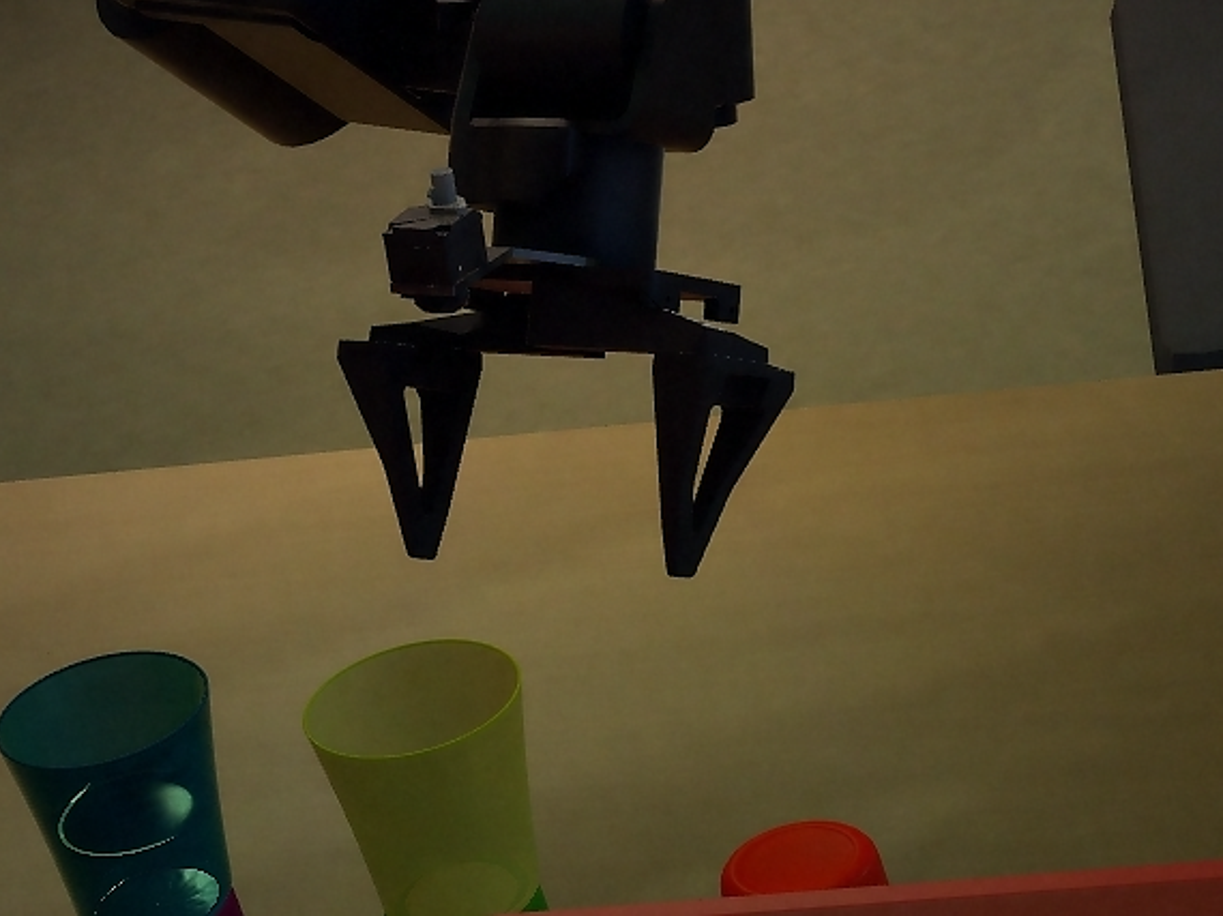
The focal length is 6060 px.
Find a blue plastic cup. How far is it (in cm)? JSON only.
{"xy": [99, 807], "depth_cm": 209.0}
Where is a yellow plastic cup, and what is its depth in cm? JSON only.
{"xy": [470, 852], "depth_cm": 206.7}
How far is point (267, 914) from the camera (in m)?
2.291
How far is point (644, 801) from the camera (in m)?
2.307
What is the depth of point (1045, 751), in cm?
227.7
